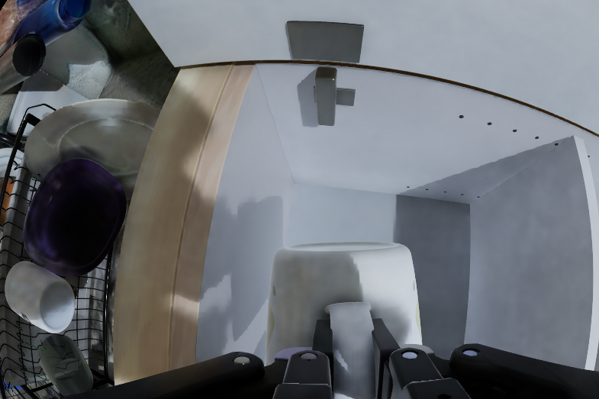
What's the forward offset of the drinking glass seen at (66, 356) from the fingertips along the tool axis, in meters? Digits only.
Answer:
0.096
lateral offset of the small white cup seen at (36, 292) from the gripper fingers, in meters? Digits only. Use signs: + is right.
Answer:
-0.362
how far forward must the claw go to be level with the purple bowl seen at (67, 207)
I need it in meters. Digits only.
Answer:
0.124
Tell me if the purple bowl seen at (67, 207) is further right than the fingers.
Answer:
no
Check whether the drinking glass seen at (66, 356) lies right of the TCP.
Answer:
no
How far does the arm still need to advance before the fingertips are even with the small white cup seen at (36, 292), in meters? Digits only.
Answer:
0.059
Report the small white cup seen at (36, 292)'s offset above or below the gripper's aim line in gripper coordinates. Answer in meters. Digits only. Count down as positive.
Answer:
0.029
